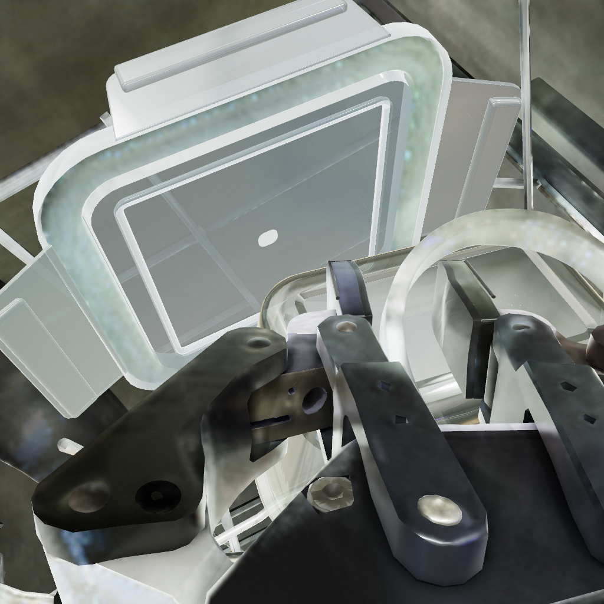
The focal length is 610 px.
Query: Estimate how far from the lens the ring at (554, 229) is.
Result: approximately 21.3cm
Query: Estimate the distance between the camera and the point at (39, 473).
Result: approximately 30.0cm
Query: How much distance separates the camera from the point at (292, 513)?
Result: approximately 8.5cm
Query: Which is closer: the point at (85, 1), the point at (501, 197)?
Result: the point at (501, 197)
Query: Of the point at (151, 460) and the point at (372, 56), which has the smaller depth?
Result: the point at (151, 460)
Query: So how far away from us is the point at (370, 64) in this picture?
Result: approximately 18.7cm
